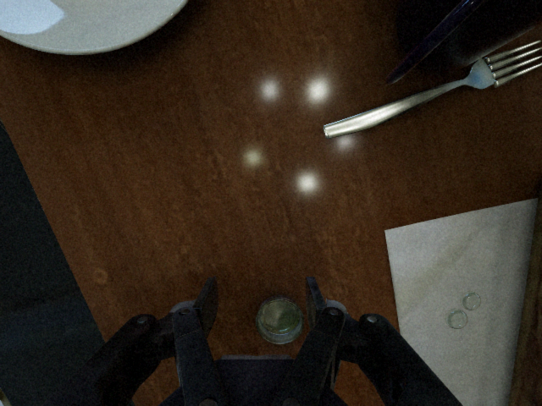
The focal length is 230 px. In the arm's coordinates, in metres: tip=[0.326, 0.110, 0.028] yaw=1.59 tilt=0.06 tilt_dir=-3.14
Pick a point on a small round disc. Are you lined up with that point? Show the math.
Small round disc: pixel (276, 320)
Where the gripper would land: (264, 264)
Error right in the picture ≈ 0.012 m
Error up in the picture ≈ -0.053 m
Picture right, in the arm's axes = (cos(yaw), sin(yaw)) = (cos(1.59), sin(1.59)) = (-0.019, 1.000)
Picture up, in the arm's axes = (-sin(yaw), cos(yaw)) = (-1.000, -0.019)
Move = error right · picture right + error up · picture up = 0.012 · (-0.019, 1.000) + (-0.053) · (-1.000, -0.019) = (0.053, 0.013) m
New position = tip + move = (0.326, 0.110) + (0.053, 0.013) = (0.379, 0.123) m
Distance to move = √(0.053² + 0.013²) = 0.055 m
Lined up (within 0.02 m)? 0.055 ≥ 0.02, so no
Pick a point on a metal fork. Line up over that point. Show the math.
Metal fork: pixel (398, 107)
Where the gripper would land: (264, 264)
Error right in the picture ≈ 0.110 m
Error up in the picture ≈ 0.136 m
Picture right, in the arm's axes = (cos(yaw), sin(yaw)) = (cos(1.59), sin(1.59)) = (-0.019, 1.000)
Picture up, in the arm's axes = (-sin(yaw), cos(yaw)) = (-1.000, -0.019)
Move = error right · picture right + error up · picture up = 0.110 · (-0.019, 1.000) + 0.136 · (-1.000, -0.019) = (-0.138, 0.107) m
New position = tip + move = (0.326, 0.110) + (-0.138, 0.107) = (0.188, 0.217) m
Distance to move = √((-0.138)² + 0.107²) = 0.175 m
Lined up before the move (within 0.02 m)? 0.175 ≥ 0.02, so no
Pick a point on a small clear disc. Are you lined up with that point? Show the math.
Small clear disc: pixel (468, 297)
Where the gripper would land: (264, 264)
Error right in the picture ≈ 0.184 m
Error up in the picture ≈ -0.027 m
Picture right, in the arm's axes = (cos(yaw), sin(yaw)) = (cos(1.59), sin(1.59)) = (-0.019, 1.000)
Picture up, in the arm's axes = (-sin(yaw), cos(yaw)) = (-1.000, -0.019)
Move = error right · picture right + error up · picture up = 0.184 · (-0.019, 1.000) + (-0.027) · (-1.000, -0.019) = (0.024, 0.185) m
New position = tip + move = (0.326, 0.110) + (0.024, 0.185) = (0.350, 0.295) m
Distance to move = √(0.024² + 0.185²) = 0.187 m
Lined up (within 0.02 m)? 0.187 ≥ 0.02, so no
